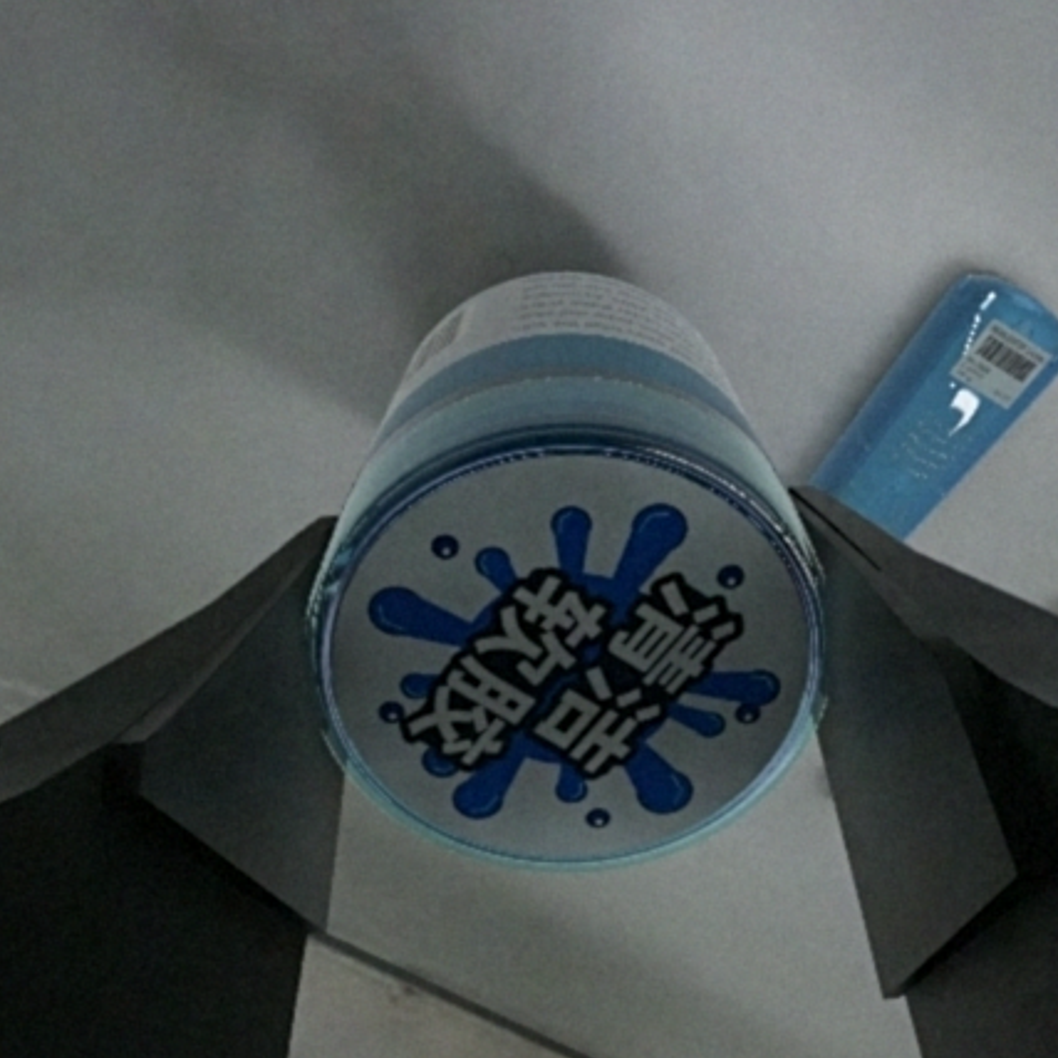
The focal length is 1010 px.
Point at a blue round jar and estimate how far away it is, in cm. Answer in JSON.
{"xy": [457, 350], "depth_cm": 14.9}
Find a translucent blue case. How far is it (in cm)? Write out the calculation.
Location: (950, 417)
Edges: (892, 369), (994, 445)
Apparent span = √((994 − 892)² + (445 − 369)²) = 127 px
Physical span ≈ 2.8 cm
Depth = focal length × physical span / apparent span = 1010 × 2.8 / 127 = 22.3 cm
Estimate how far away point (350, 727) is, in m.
0.124
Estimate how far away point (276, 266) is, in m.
0.209
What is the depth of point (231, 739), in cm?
9.5
